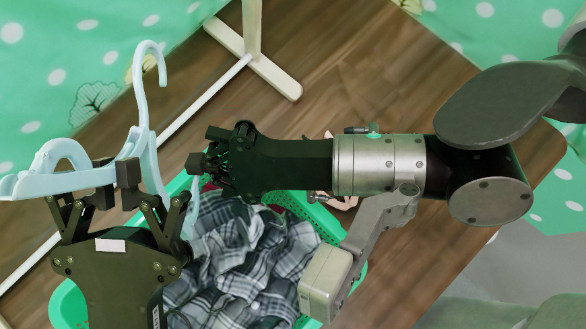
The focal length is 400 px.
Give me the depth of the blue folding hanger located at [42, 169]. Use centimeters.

The blue folding hanger located at [42, 169] appears at a camera distance of 17.3 cm.

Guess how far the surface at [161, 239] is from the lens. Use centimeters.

The surface at [161, 239] lies at roughly 23.5 cm from the camera.

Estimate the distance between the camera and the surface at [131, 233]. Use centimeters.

The surface at [131, 233] lies at roughly 24.5 cm from the camera.

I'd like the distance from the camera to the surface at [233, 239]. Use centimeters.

Looking through the camera, the surface at [233, 239] is about 51.6 cm away.

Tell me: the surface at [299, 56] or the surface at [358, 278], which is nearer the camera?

Of the surface at [299, 56] and the surface at [358, 278], the lower depth value goes to the surface at [358, 278].

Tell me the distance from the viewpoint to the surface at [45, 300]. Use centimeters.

The surface at [45, 300] appears at a camera distance of 57.2 cm.

